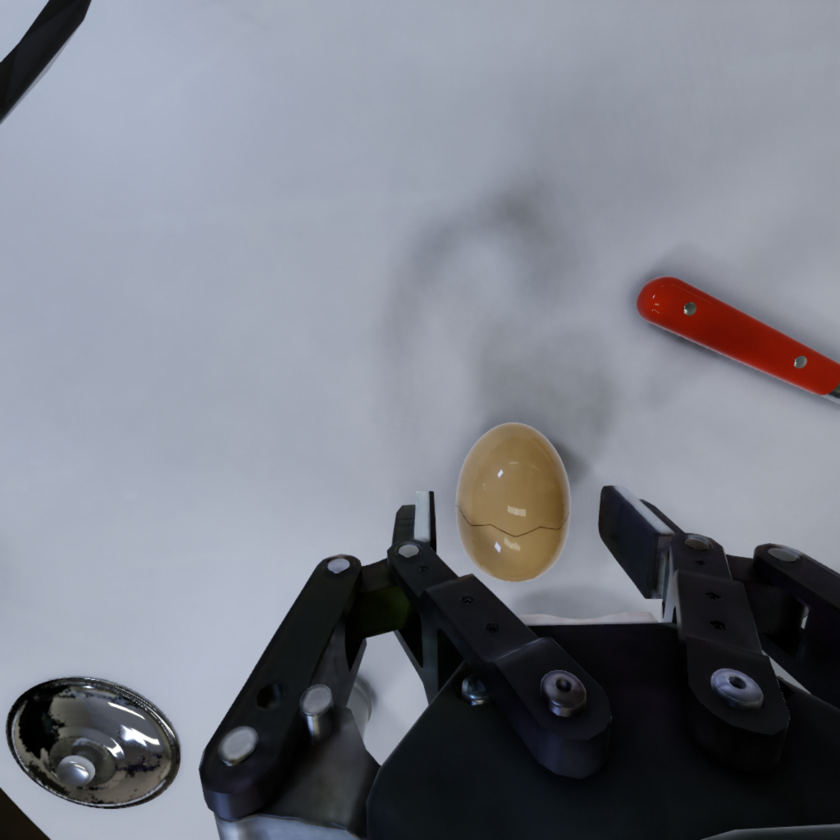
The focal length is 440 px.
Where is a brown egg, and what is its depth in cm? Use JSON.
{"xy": [515, 480], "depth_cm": 15.3}
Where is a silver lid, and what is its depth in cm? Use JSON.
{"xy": [95, 732], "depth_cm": 22.9}
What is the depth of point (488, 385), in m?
0.18
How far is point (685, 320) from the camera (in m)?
0.16
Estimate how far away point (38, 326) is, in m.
0.18
